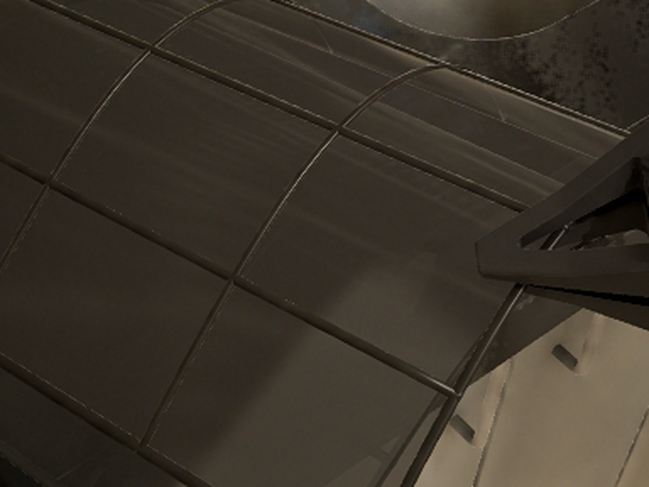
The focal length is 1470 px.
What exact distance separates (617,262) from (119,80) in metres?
0.228

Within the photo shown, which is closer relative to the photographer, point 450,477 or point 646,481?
point 450,477

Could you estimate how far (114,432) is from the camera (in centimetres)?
53.4

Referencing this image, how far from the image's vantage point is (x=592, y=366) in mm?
1048

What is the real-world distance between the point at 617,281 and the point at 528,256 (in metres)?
0.032

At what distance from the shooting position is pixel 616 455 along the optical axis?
124.5 cm

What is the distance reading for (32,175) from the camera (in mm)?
588

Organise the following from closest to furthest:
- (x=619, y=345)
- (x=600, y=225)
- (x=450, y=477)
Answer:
1. (x=600, y=225)
2. (x=450, y=477)
3. (x=619, y=345)

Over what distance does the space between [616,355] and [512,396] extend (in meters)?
0.130

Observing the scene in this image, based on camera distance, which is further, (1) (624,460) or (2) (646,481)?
(2) (646,481)

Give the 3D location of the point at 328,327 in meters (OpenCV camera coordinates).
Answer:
(0.001, 0.029, 0.509)

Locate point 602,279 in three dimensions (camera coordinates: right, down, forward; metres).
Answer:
(0.089, 0.012, 0.471)

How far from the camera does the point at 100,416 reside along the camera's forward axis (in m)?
0.539

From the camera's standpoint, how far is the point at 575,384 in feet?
3.443

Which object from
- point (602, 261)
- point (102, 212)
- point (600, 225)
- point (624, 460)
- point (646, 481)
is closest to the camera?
point (602, 261)

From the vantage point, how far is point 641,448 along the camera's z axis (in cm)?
128.8

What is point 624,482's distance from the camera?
1.323 meters

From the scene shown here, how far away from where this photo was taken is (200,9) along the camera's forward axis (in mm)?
618

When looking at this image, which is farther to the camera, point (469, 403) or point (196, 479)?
point (469, 403)

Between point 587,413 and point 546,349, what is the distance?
0.171 m

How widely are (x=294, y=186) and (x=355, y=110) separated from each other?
40mm

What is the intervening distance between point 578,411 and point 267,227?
612 mm

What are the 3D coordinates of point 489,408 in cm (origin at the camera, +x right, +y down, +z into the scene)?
(9.9, 9.9, 88.2)
